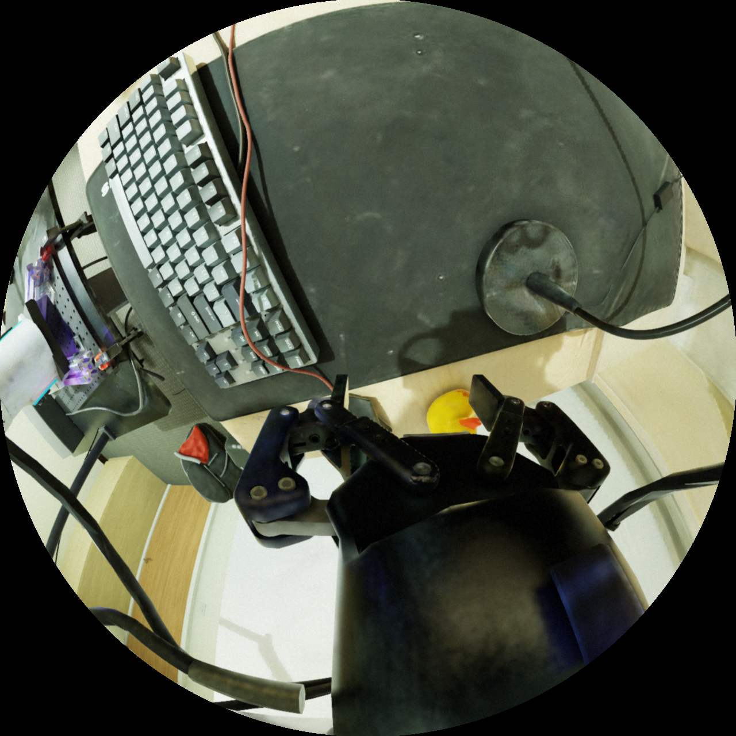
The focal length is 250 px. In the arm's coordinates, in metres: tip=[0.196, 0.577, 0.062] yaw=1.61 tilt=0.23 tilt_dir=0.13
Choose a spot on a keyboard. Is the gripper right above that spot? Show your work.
Keyboard: at (188, 267)
Spot straight below the gripper: (394, 321)
Gap right in the image ≈ -0.185 m
Gap up in the image ≈ 0.075 m
Image right, in the arm's axes = (cos(yaw), sin(yaw)) = (cos(1.61), sin(1.61)) = (-0.039, 0.999)
Image up, in the arm's axes = (-sin(yaw), cos(yaw)) = (-0.999, -0.039)
Move = gap right × image right + gap up × image up = -0.185 × (-0.039, 0.999) + 0.075 × (-0.999, -0.039) = (-0.068, -0.188) m
New position = tip + move = (0.196, 0.577) + (-0.068, -0.188) = (0.128, 0.389) m
Distance to move = √((-0.068)² + (-0.188)²) = 0.200 m
Lined up (within 0.02 m)? 0.200 ≥ 0.02, so no
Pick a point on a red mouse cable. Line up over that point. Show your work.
Red mouse cable: at (244, 181)
Spot straight below the gripper: (394, 321)
Gap right in the image ≈ -0.125 m
Gap up in the image ≈ 0.138 m
Image right, in the arm's axes = (cos(yaw), sin(yaw)) = (cos(1.61), sin(1.61)) = (-0.039, 0.999)
Image up, in the arm's axes = (-sin(yaw), cos(yaw)) = (-0.999, -0.039)
Move = gap right × image right + gap up × image up = -0.125 × (-0.039, 0.999) + 0.138 × (-0.999, -0.039) = (-0.133, -0.130) m
New position = tip + move = (0.196, 0.577) + (-0.133, -0.130) = (0.063, 0.447) m
Distance to move = √((-0.133)² + (-0.130)²) = 0.186 m
Already lined up (within 0.02 m)? 0.186 ≥ 0.02, so no
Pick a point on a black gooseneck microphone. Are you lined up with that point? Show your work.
Black gooseneck microphone: at (518, 261)
Spot straight below the gripper: (394, 321)
Gap right in the image ≈ 0.108 m
Gap up in the image ≈ 0.076 m
Image right, in the arm's axes = (cos(yaw), sin(yaw)) = (cos(1.61), sin(1.61)) = (-0.039, 0.999)
Image up, in the arm's axes = (-sin(yaw), cos(yaw)) = (-0.999, -0.039)
Move = gap right × image right + gap up × image up = 0.108 × (-0.039, 0.999) + 0.076 × (-0.999, -0.039) = (-0.080, 0.105) m
New position = tip + move = (0.196, 0.577) + (-0.080, 0.105) = (0.116, 0.682) m
Distance to move = √((-0.080)² + 0.105²) = 0.132 m
Lined up (within 0.02 m)? 0.132 ≥ 0.02, so no
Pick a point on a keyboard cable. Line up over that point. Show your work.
Keyboard cable: at (240, 157)
Spot straight below the gripper: (394, 321)
Gap right in the image ≈ -0.134 m
Gap up in the image ≈ 0.164 m
Image right, in the arm's axes = (cos(yaw), sin(yaw)) = (cos(1.61), sin(1.61)) = (-0.039, 0.999)
Image up, in the arm's axes = (-sin(yaw), cos(yaw)) = (-0.999, -0.039)
Move = gap right × image right + gap up × image up = -0.134 × (-0.039, 0.999) + 0.164 × (-0.999, -0.039) = (-0.159, -0.140) m
New position = tip + move = (0.196, 0.577) + (-0.159, -0.140) = (0.037, 0.437) m
Distance to move = √((-0.159)² + (-0.140)²) = 0.212 m
Already lined up (within 0.02 m)? 0.212 ≥ 0.02, so no
